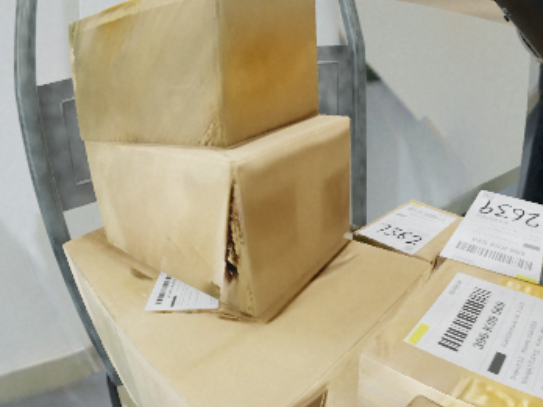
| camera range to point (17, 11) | 30.5cm |
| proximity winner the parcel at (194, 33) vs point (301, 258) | The parcel at (194, 33) |
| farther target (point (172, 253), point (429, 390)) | Point (172, 253) |
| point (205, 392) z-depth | 16.9cm |
